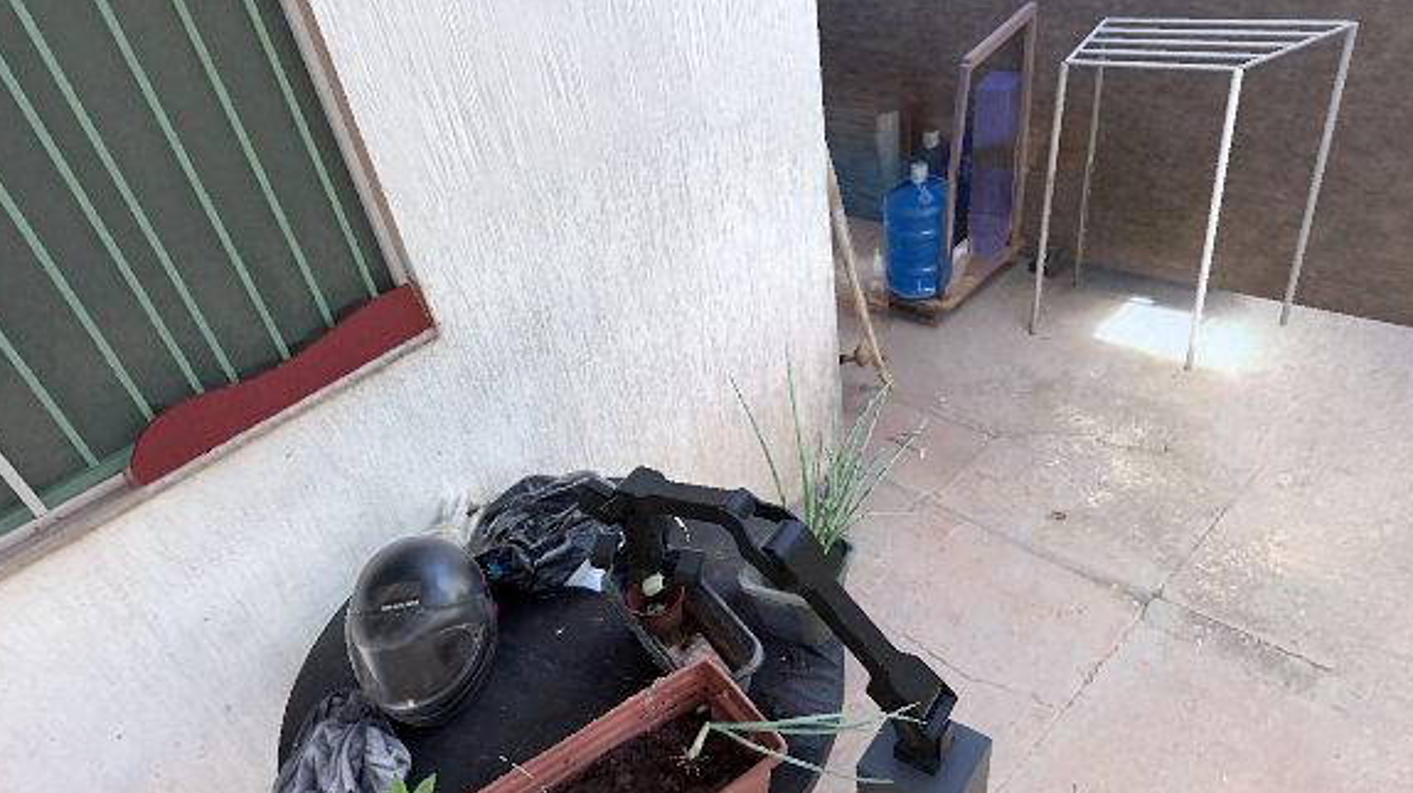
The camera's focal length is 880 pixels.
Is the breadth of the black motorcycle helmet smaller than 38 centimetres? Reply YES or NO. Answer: YES
